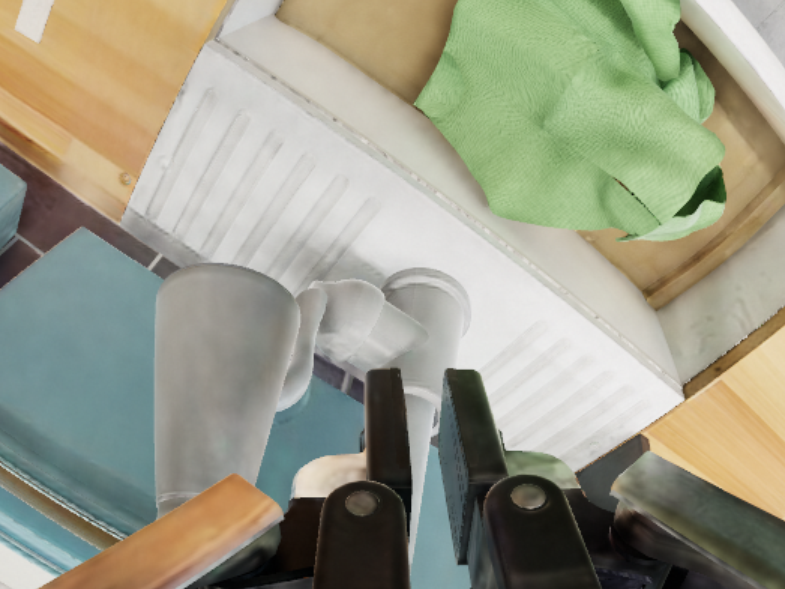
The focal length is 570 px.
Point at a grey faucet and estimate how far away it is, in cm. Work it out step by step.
Pixel: (248, 340)
Opposite edges: (154, 391), (280, 391)
Apparent size = 280 − 154 = 126 px
Physical size ≈ 3.0 cm
Distance = focal length × physical size ÷ apparent size = 570 × 3.0 ÷ 126 = 13.6 cm
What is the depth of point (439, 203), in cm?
26.3
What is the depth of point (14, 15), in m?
0.230
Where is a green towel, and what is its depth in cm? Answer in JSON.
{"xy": [559, 119], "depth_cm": 25.8}
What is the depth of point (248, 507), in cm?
6.9
